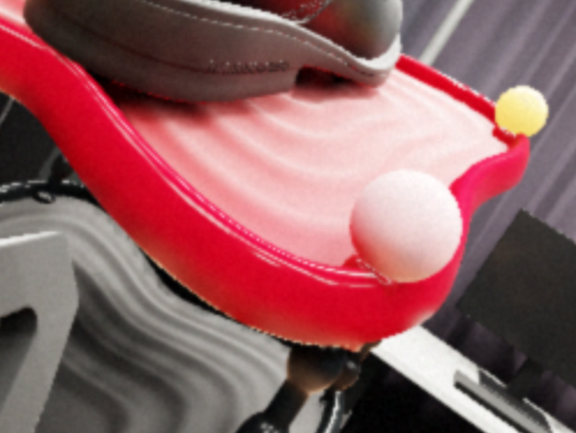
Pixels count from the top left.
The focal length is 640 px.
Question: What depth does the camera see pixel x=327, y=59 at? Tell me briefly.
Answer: I'd say 27.8 centimetres.

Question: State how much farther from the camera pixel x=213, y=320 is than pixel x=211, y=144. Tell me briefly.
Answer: Looks like 21.2 centimetres.

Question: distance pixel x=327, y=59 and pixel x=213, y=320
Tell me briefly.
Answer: I get 21.7 centimetres.

